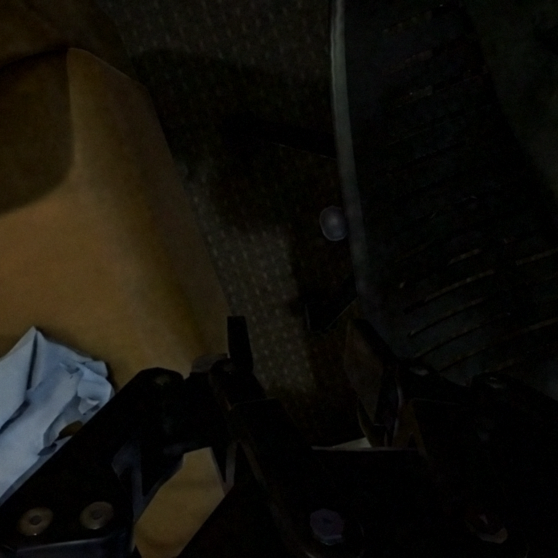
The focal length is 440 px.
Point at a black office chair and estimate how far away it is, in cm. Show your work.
Pixel: (386, 217)
Opposite edges: (326, 31), (463, 353)
Span in pixels = √((463 - 326)² + (353 - 31)²) = 350 px
Actual span ≈ 32.0 cm
Distance from the camera = focal length × actual span / span in pixels = 440 × 32.0 / 350 = 40.2 cm
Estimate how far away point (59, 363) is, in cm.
41.1
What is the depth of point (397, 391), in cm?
12.6
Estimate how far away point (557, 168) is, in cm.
36.3
